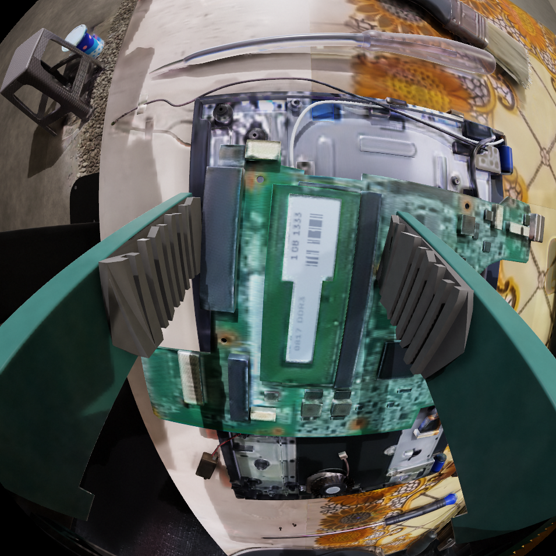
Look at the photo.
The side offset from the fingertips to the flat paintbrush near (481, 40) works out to 126 millimetres right.
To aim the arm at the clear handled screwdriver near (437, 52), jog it 78 millimetres right and 88 millimetres up.
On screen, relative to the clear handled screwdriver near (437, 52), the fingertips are lower.
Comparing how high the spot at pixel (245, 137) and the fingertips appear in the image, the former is higher.
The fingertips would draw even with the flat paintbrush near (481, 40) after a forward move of 83 millimetres.
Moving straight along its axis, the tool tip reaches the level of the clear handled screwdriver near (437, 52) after 64 millimetres.
